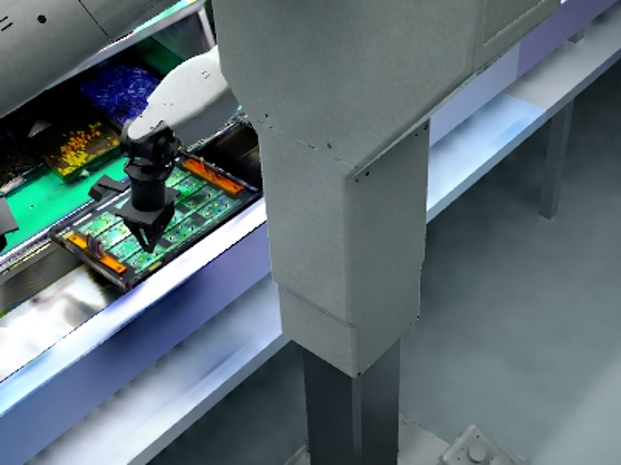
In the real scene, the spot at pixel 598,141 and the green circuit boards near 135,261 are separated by 7 ft, point to point.
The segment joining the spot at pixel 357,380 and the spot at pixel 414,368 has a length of 3 ft.
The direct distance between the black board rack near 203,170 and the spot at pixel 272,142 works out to 2 ft.
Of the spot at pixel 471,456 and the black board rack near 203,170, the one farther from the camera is the black board rack near 203,170.
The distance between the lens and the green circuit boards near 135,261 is 6 ft.
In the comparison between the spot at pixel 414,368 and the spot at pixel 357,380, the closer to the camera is the spot at pixel 357,380.
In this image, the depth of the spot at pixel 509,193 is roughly 10 ft.
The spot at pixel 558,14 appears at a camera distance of 8 ft.
